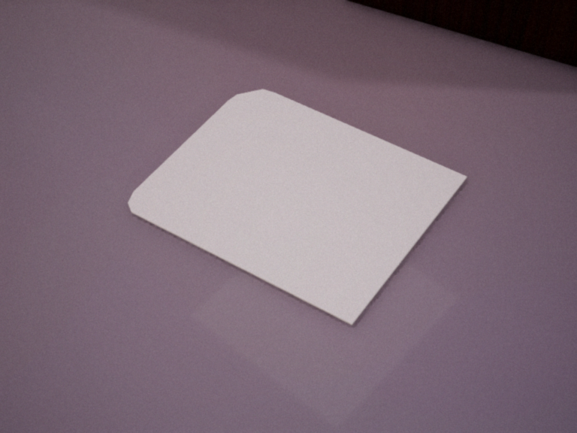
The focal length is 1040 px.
(1) Under 0.3 m from the camera, the white card at (279, 219)?
Solution: nope
(2) Tell me by how much the surface at (449, 7) is farther from the camera than the surface at (420, 255).
Solution: 0.073 m
(3) Compared with the surface at (420, 384), is the surface at (555, 5) closer to the camera?
Solution: nope
(4) What is the Euclidean distance between the white card at (279, 219) and the surface at (205, 228)?
Solution: 0.031 m
